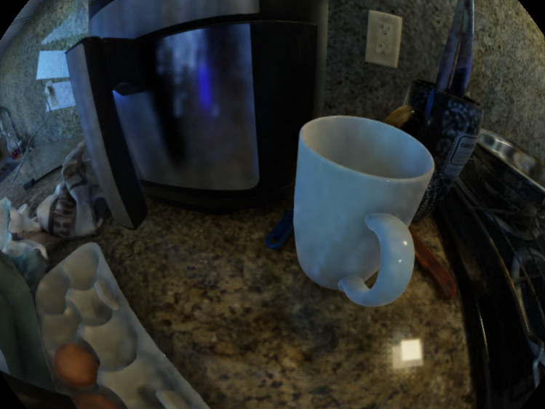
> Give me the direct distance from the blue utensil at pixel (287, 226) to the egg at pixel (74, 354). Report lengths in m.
0.231m
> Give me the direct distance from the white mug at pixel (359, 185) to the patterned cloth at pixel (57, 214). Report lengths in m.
0.350m
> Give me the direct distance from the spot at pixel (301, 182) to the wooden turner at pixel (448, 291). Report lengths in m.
0.183m
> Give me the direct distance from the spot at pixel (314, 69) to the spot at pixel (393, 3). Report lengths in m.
0.335m
